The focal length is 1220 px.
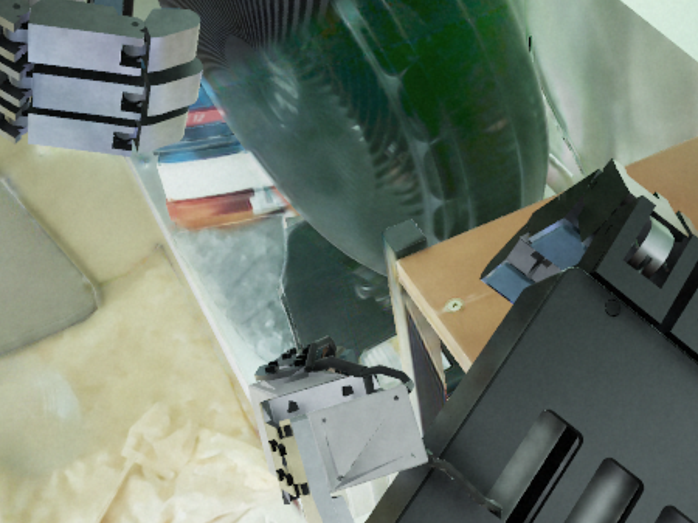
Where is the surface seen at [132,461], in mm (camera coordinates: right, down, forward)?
(-261, 241, 1463)

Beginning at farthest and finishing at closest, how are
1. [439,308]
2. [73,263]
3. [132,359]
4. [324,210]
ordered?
[73,263]
[132,359]
[324,210]
[439,308]

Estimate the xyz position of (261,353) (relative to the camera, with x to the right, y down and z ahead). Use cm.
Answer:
(-9.7, 10.1, 134.7)

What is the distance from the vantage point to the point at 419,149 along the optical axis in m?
0.92

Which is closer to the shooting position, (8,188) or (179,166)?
(179,166)

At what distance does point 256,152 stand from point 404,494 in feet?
2.92

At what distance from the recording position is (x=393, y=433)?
33.9 centimetres

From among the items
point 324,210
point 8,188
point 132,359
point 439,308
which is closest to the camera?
point 439,308

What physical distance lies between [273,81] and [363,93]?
0.428 feet

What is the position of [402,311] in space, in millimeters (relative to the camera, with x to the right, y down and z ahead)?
(29, 27, 670)

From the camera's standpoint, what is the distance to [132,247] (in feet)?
5.79

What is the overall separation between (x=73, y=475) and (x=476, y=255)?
966 millimetres

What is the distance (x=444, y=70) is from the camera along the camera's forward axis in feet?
2.92

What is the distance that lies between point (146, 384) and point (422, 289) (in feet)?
3.28

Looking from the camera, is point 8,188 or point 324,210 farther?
point 8,188

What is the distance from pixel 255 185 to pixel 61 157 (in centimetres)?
59.2

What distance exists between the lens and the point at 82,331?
1.65m

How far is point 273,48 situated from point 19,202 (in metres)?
0.96

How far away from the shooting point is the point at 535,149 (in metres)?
0.95

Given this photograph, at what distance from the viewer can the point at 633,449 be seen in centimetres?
36.8

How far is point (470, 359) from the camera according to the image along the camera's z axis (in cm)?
57.9

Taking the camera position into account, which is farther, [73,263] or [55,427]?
[73,263]

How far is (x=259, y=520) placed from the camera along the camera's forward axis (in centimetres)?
139.6
